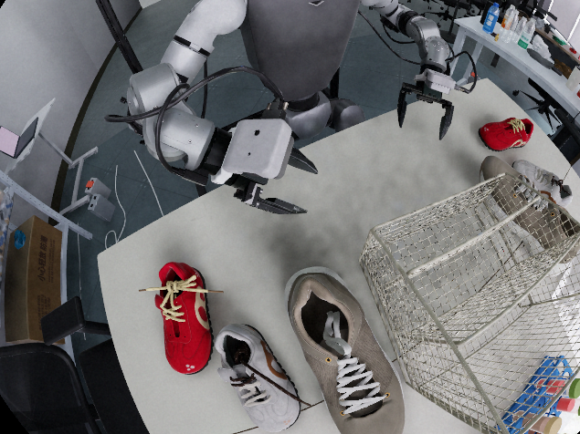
Input: More than 40cm between the camera and the small grey shoe at (x=270, y=407)? True or false?
Output: False
Input: Work out how far the large grey brown shoe at (x=318, y=314) is from the camera's viewpoint. Answer in centimeters.
Output: Around 29.8cm
Input: Answer this for the image: the small red shoe at (x=507, y=129) closer to the camera than the wire basket at (x=491, y=408)? True or false?
Output: False
Input: Less than 60cm from the camera: is that where the surface at (x=238, y=11) is? True or false?
Output: True
Input: What's the depth of the surface at (x=487, y=167) in this frame? Answer in centimeters.
Output: Around 33.7cm
Input: How far does the camera sit from the surface at (x=164, y=274)? Answer in centimeters.
Output: Around 32.4cm
Input: Which has the lower depth value, the surface at (x=335, y=334) or the surface at (x=485, y=25)?
Output: The surface at (x=335, y=334)
Input: What is the distance between the large grey brown shoe at (x=318, y=314) and the wire basket at (x=491, y=408), measured point to point? Answer in centimeters.
Output: Around 23.0cm
